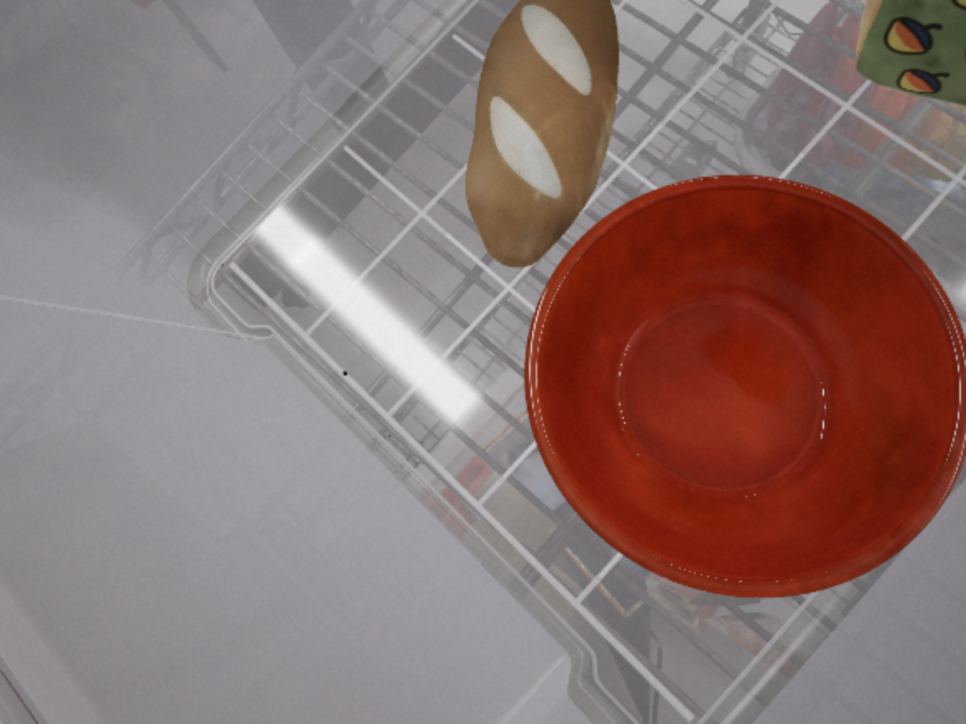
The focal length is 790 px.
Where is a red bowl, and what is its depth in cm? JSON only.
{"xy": [663, 379], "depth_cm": 34.8}
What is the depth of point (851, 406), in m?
0.324
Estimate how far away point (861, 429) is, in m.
0.318
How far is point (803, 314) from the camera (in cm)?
33.9
